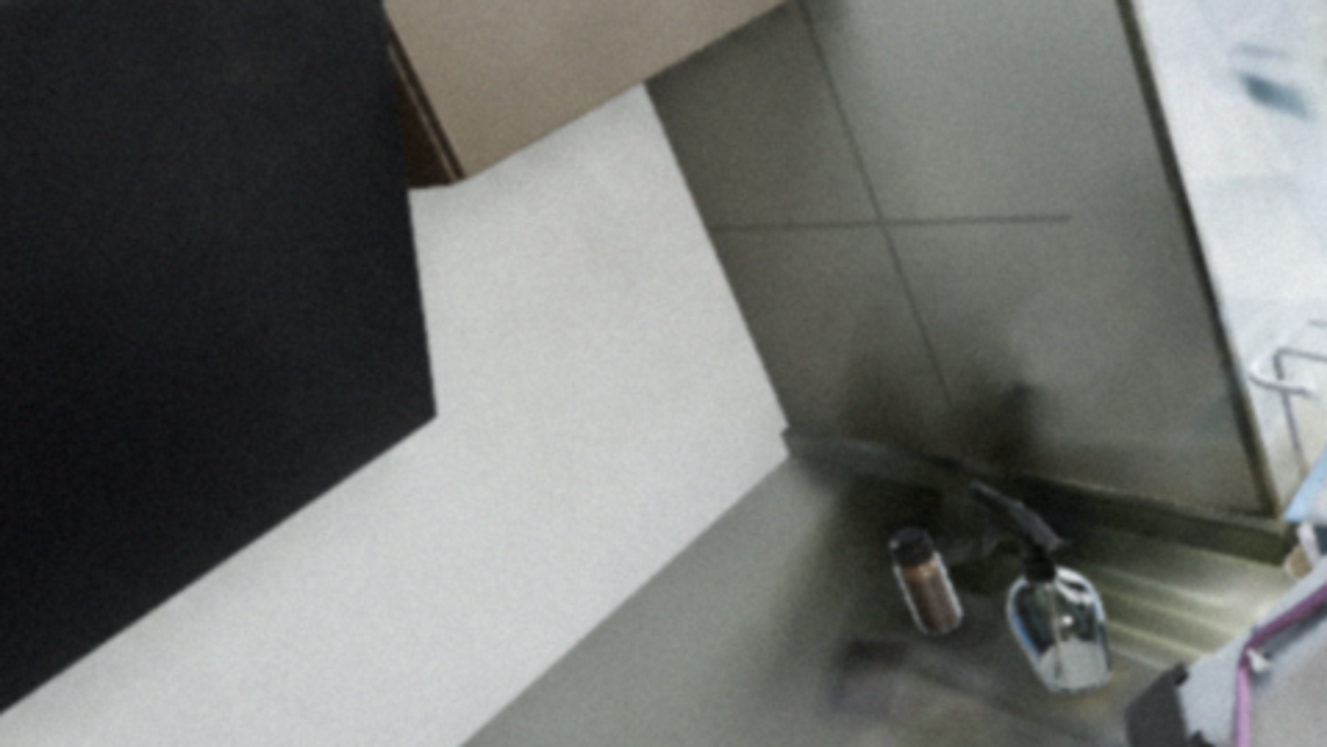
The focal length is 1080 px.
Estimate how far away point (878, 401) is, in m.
1.208
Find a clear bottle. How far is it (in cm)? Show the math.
Location: (1064, 648)
Opposite edges: (1019, 643), (1104, 624)
Size in pixels = sqrt((1104 - 1019)^2 + (643 - 624)^2) = 87 px
Real size ≈ 6.5 cm
Depth = focal length * real size / size in pixels = 1080 * 6.5 / 87 = 80.7 cm
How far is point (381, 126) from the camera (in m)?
0.741
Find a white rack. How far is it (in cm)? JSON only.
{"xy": [1306, 392], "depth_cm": 74.9}
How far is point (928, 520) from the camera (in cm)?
113.6
